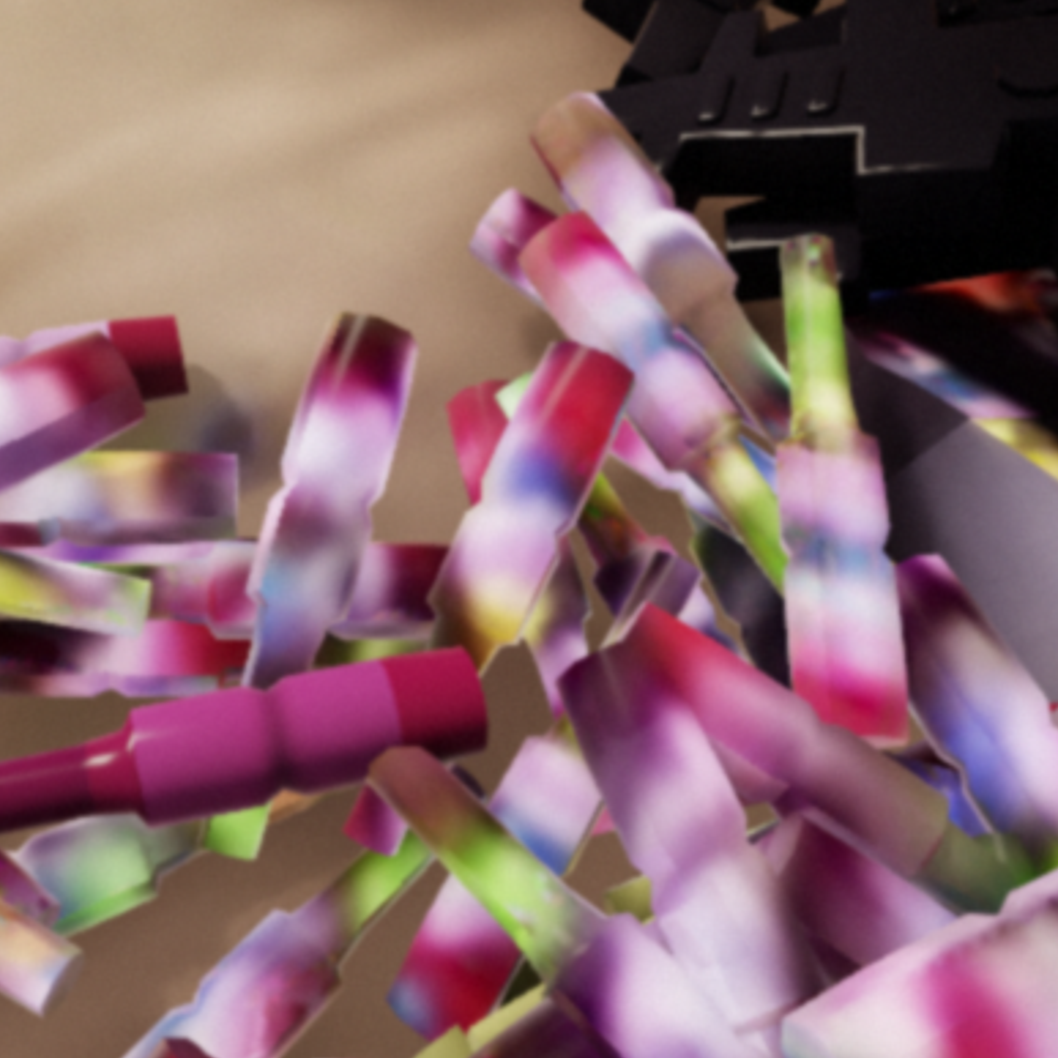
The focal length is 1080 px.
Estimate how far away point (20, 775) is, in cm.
9.2
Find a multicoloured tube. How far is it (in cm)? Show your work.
Position in the image: (373, 354)
Endpoints: (277, 492), (371, 518)
Size in the image = √((371 - 277)² + (518 - 492)²) = 98 px
True size ≈ 1.0 cm
Distance = focal length · true size / size in the image = 1080 · 1.0 / 98 = 11.0 cm
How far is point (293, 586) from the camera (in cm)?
10.7
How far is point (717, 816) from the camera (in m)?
0.089
